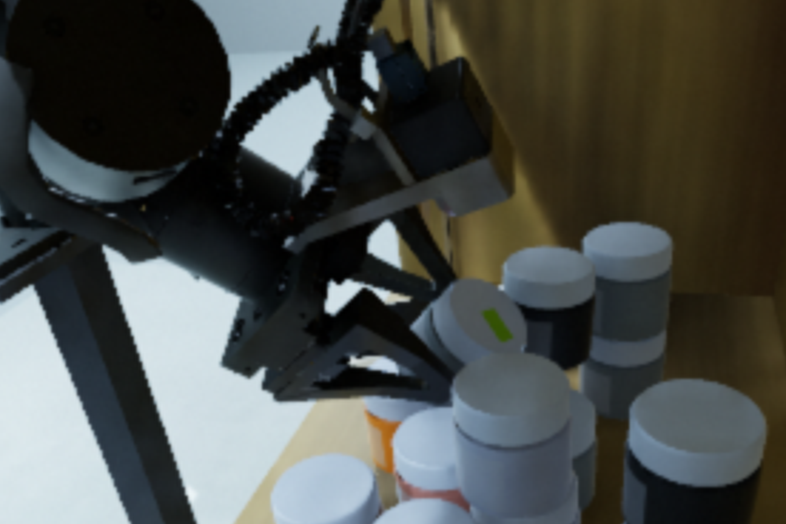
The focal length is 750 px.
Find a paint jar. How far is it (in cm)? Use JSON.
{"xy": [542, 474], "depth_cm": 28.8}
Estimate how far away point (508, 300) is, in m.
0.368
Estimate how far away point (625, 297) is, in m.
0.389
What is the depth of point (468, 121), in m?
0.254
